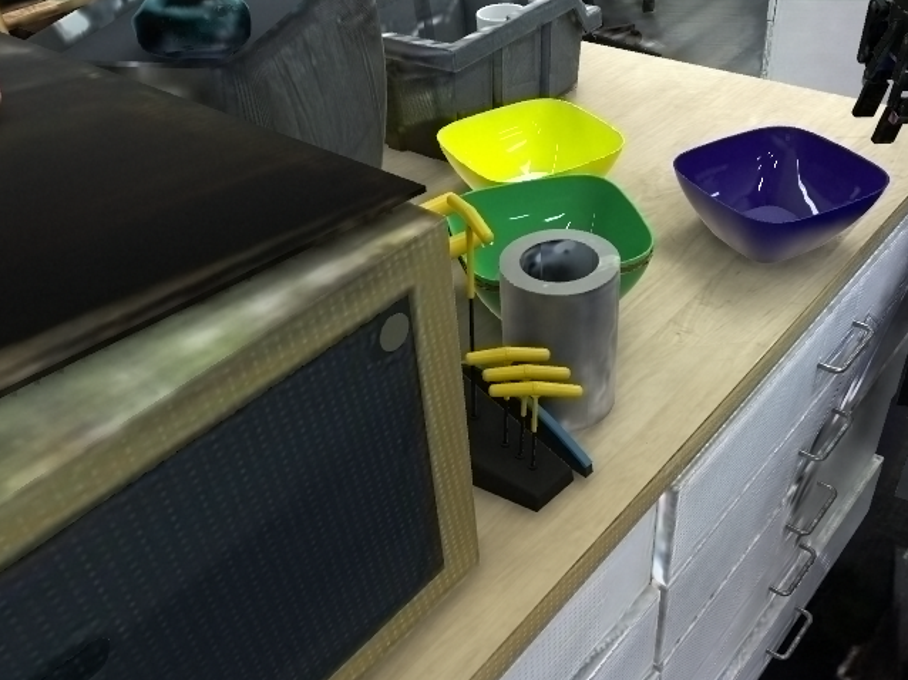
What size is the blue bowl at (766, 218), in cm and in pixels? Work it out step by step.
Real size ≈ 19.9 cm
Edges: (700, 216), (868, 160)
Size in pixels = √((868 − 700)² + (216 − 160)²) = 177 px
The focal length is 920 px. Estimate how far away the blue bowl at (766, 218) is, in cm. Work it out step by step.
Distance = focal length × real size / size in pixels = 920 × 19.9 / 177 = 103.4 cm
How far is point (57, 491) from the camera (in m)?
0.401
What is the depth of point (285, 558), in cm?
54.1
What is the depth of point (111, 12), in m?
1.002
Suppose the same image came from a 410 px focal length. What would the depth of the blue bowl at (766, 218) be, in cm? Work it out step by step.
Distance = focal length × real size / size in pixels = 410 × 19.9 / 177 = 46.1 cm
